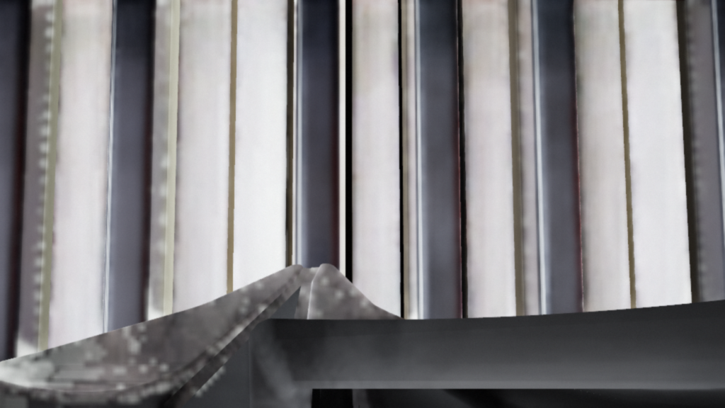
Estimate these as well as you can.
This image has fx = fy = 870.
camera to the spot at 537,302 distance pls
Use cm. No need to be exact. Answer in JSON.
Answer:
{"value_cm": 19}
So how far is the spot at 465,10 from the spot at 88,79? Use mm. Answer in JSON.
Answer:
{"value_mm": 92}
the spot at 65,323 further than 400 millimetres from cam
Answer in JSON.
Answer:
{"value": false}
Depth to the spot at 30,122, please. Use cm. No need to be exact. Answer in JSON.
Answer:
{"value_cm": 19}
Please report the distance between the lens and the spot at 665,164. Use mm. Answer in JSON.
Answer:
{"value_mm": 206}
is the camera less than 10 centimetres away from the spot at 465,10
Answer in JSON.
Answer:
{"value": false}
